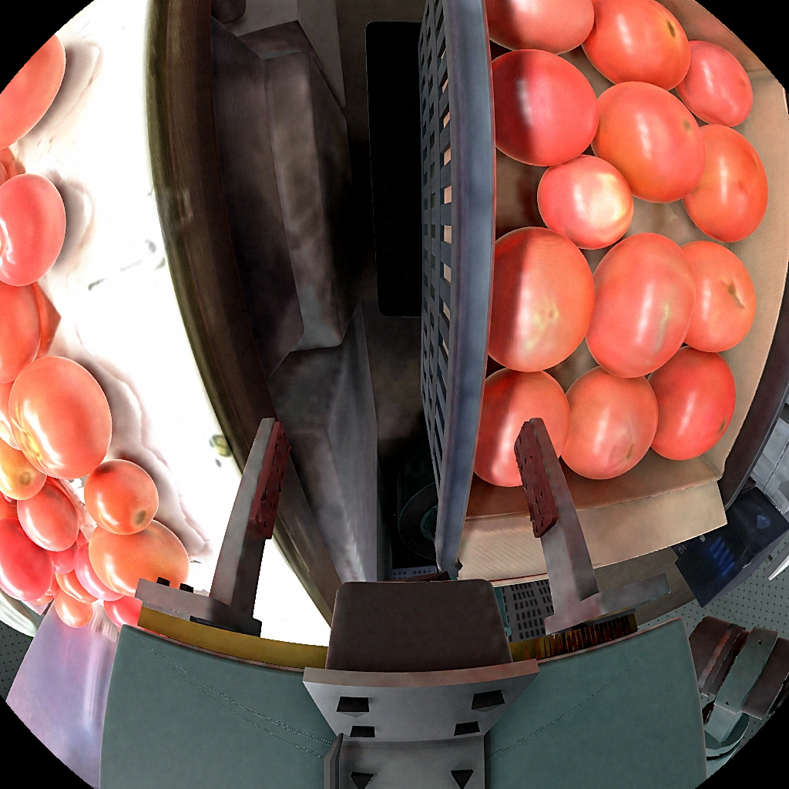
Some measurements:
Question: Where does the tomato at (530, 112) sit, left or right, with respect to the gripper?
Answer: Right, as far as I can tell.

Question: How far does the plastic crate at (459, 434) sit to either side of the jaws in millimetres?
Answer: 28 mm to the right, more or less.

Question: Must the end effector translate rightward to align with the spot at (545, 99)? Return a boolean.
Answer: true

Question: Which one's closer to the fingers, the spot at (447, 413) or the black rectangular slab at (397, 86)?
Answer: My pick is the spot at (447, 413).

Question: Whether the spot at (233, 326) is to the gripper's right. Return a boolean.
Answer: false

Question: would 50 mm of forward travel leave the gripper short of the plastic crate at (459, 434)
Return a boolean.
Answer: false

Question: Tell me how much farther the gripper must advance to line up with the tomato at (530, 112). [millimetres]
Answer: 123 mm in the pointing direction.

